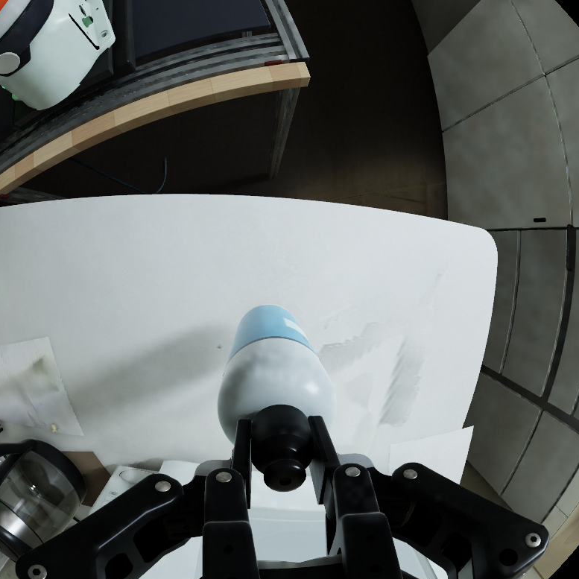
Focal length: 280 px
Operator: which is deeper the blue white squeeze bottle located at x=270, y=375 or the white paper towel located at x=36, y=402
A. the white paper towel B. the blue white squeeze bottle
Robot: A
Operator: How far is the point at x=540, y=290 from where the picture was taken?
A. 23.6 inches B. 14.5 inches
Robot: A
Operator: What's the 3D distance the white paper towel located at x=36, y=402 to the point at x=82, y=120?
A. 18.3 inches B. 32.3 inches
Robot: A
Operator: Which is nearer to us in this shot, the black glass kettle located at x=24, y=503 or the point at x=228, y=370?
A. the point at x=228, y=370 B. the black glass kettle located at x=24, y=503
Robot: A
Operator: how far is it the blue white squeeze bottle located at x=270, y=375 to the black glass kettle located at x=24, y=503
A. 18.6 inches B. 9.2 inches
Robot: A
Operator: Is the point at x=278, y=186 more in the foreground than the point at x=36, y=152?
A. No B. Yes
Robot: A
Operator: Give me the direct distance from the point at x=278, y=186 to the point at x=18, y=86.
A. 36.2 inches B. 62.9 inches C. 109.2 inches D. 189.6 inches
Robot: A
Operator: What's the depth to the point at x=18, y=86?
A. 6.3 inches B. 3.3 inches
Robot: A
